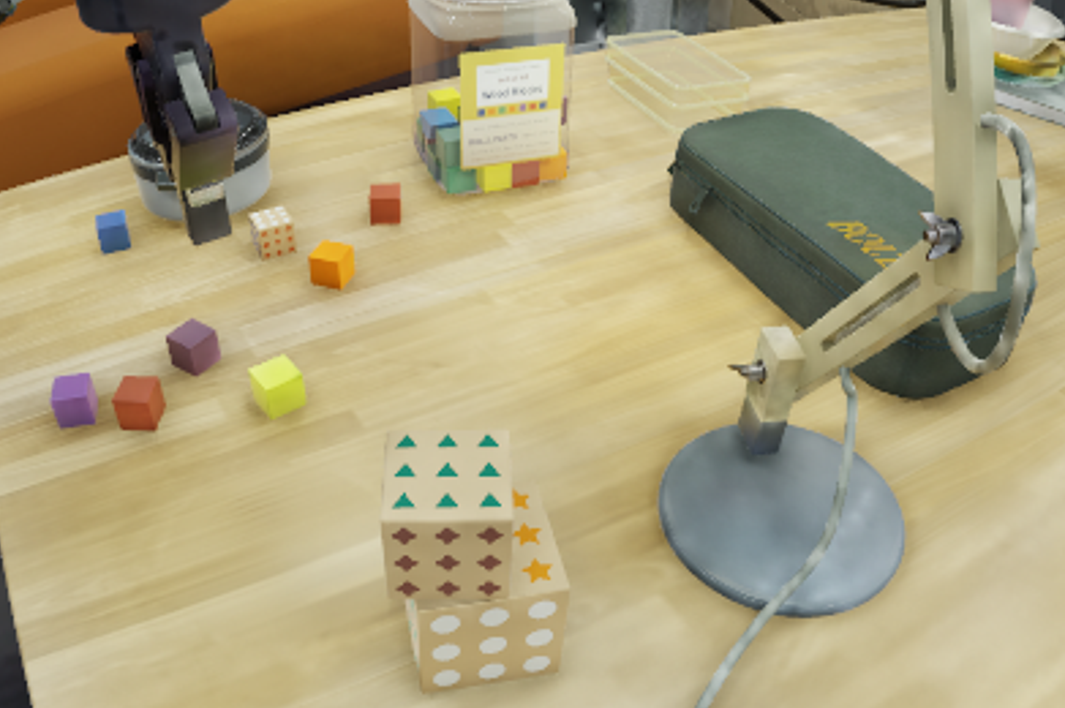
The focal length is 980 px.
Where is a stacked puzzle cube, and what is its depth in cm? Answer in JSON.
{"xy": [464, 529], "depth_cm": 39.2}
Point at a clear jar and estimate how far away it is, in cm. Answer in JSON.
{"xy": [464, 61], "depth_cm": 74.1}
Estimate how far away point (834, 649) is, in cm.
47.0
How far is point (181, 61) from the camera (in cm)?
39.7
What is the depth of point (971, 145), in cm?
32.2
